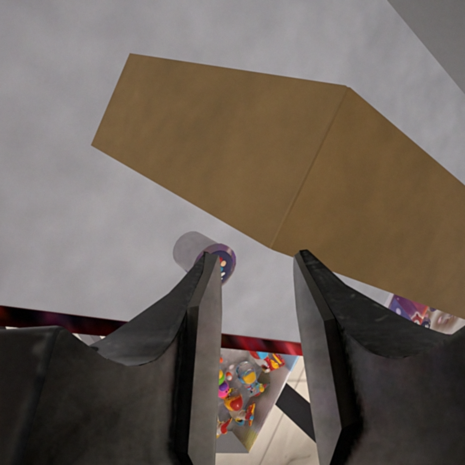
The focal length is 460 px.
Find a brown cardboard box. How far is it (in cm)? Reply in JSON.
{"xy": [337, 178], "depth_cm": 22.0}
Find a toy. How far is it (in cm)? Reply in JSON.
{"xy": [250, 383], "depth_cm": 93.6}
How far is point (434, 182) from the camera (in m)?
0.269
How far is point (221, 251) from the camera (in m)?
0.438
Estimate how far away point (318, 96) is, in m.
0.214
